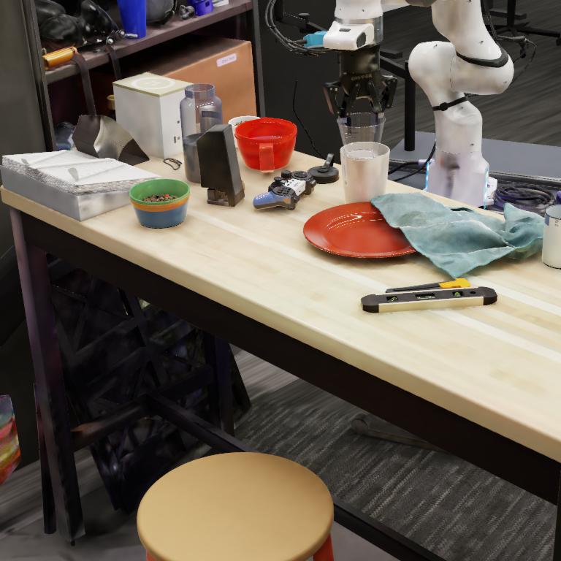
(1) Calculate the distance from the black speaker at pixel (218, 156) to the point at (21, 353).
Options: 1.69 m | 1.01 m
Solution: 1.01 m
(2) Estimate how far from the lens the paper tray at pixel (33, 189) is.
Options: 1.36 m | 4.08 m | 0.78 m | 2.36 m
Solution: 2.36 m
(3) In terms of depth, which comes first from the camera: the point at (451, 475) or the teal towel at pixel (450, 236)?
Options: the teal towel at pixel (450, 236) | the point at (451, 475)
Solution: the teal towel at pixel (450, 236)
